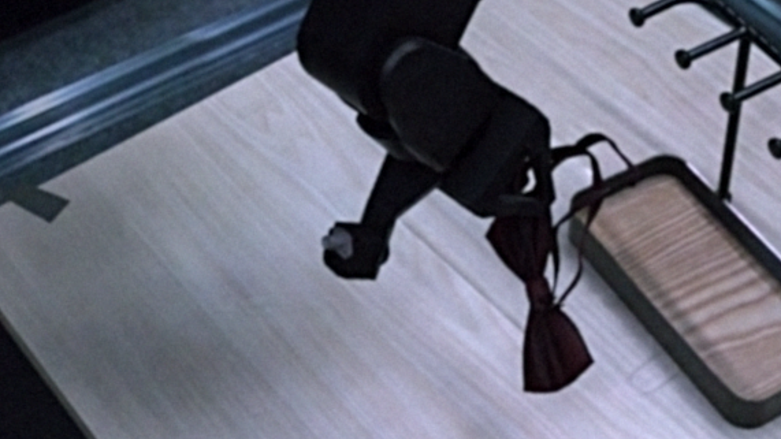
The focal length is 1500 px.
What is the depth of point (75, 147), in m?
2.04
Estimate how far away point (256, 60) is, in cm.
215.4
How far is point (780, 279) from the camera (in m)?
1.02
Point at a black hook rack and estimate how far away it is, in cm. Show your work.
Pixel: (662, 256)
Endpoints: (701, 392), (769, 41)
Apparent size = sqrt((769 - 701)**2 + (392 - 41)**2) = 358 px
True size ~ 22.8 cm
Distance from the camera = focal length * true size / apparent size = 1500 * 22.8 / 358 = 95.5 cm
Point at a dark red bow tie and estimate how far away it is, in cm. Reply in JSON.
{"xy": [546, 372], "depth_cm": 88.8}
